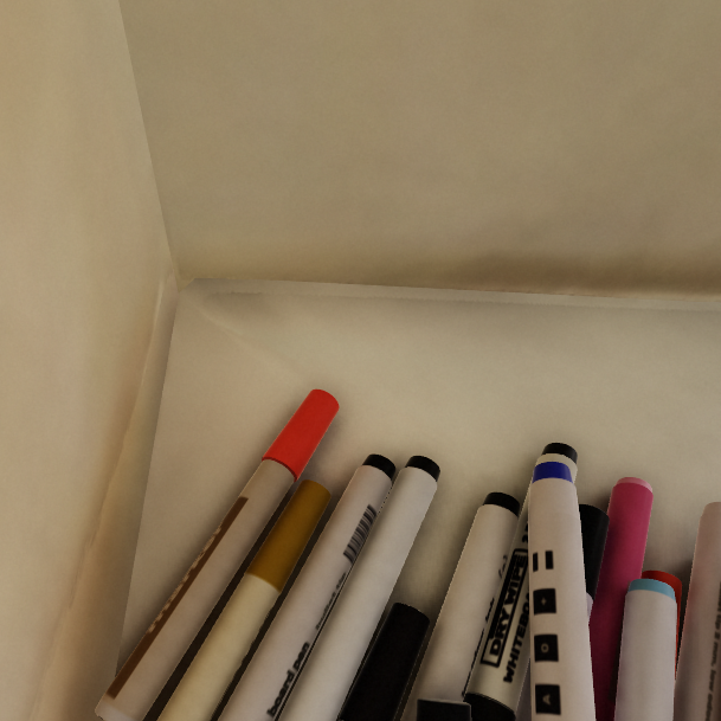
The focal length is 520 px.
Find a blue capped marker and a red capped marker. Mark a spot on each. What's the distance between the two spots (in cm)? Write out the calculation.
Blue capped marker: at (566, 681), depth ≈ 15.0 cm
Red capped marker: at (152, 648), depth ≈ 15.9 cm
Gap across the image ≈ 12.2 cm
Depth gap = 15.9 - 15.0 = 0.9 cm
Straight-line distance = √(gap across the image² + depth gap²) = √(12.2² + 0.9²) = 12.2 cm
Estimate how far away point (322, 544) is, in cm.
18.3
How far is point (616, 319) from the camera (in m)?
0.277
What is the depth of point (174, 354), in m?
0.234
